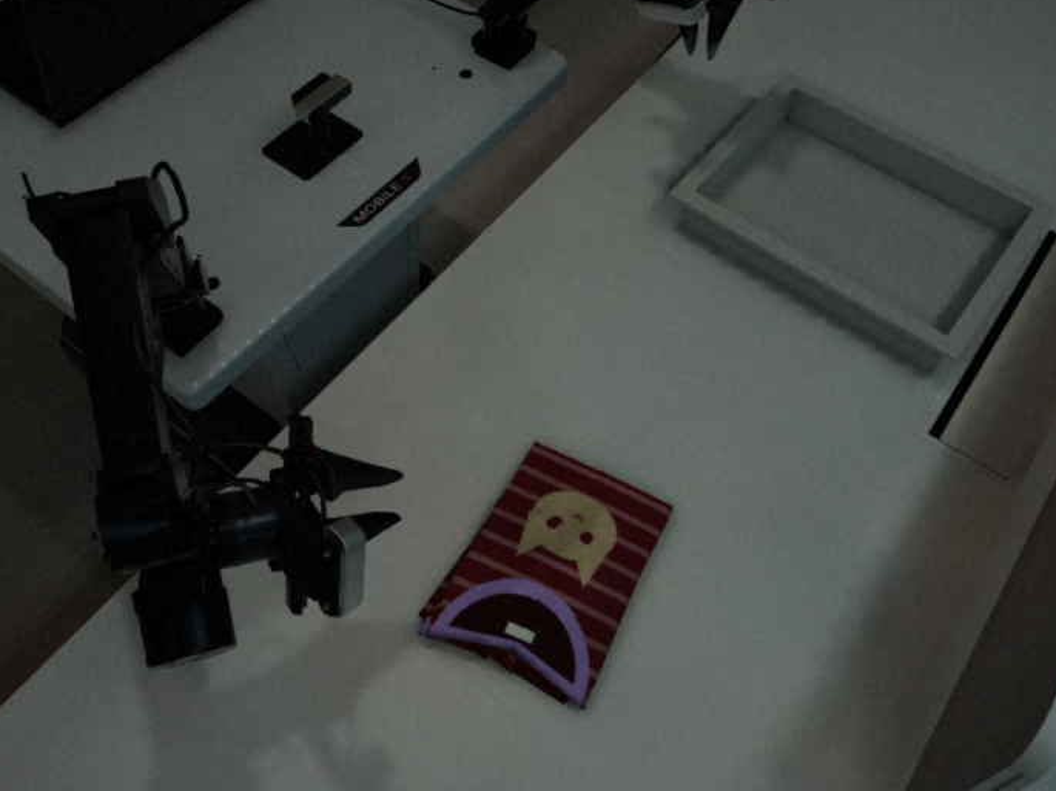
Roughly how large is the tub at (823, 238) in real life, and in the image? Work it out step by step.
Physical size: about 37.1 cm
Edge pixels: (727, 134), (1000, 294)
Size in the image = sqrt((1000 - 727)^2 + (294 - 134)^2) = 316 px
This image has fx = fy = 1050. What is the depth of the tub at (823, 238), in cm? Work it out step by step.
Distance = focal length * physical size / size in the image = 1050 * 37.1 / 316 = 123.3 cm
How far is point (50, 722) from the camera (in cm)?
94.1
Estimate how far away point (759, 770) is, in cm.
93.3
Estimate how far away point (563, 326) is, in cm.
121.4
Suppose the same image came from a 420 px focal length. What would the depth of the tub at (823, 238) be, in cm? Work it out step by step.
Distance = focal length * physical size / size in the image = 420 * 37.1 / 316 = 49.3 cm
